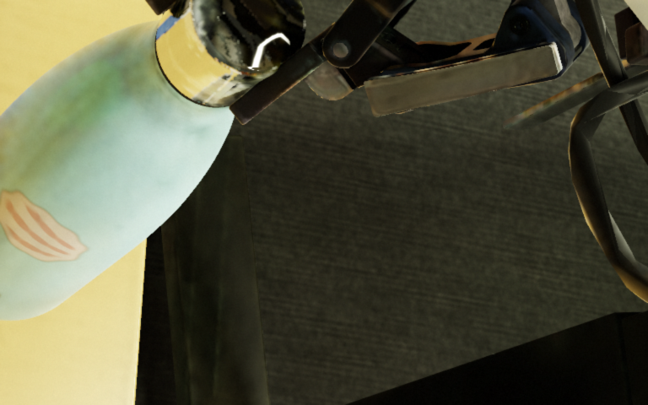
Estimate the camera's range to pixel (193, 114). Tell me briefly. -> Looks like 666 mm.
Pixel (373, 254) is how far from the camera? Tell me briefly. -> 1886 mm or so.
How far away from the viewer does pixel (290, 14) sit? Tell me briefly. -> 640 mm.
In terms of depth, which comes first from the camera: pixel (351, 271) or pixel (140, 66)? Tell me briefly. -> That's pixel (140, 66).
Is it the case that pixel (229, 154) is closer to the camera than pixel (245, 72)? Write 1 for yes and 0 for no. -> 0
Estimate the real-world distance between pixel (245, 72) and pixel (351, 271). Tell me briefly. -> 1245 mm
